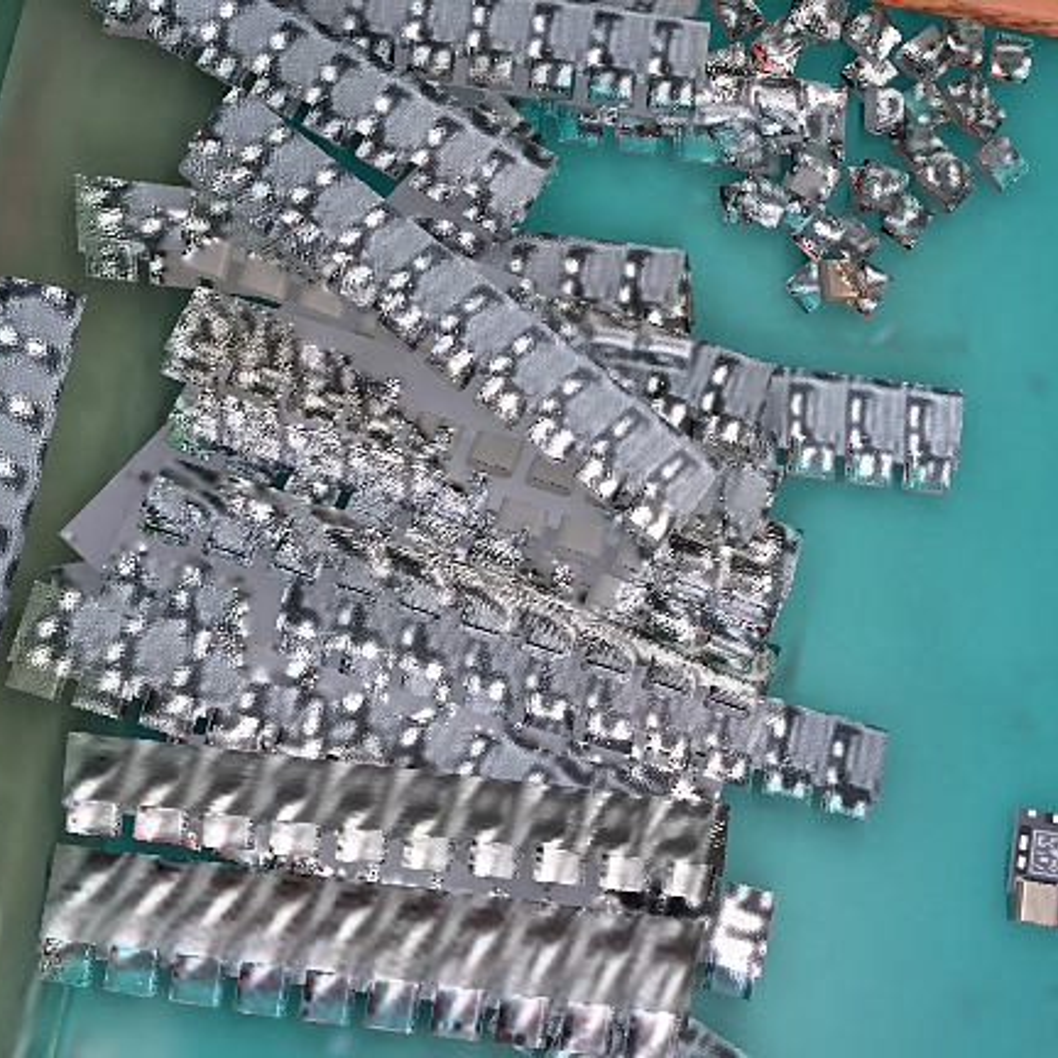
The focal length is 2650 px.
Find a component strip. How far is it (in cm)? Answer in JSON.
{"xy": [904, 412], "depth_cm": 47.3}
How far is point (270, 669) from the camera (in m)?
0.444
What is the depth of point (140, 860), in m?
0.439
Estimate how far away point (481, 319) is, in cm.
45.5
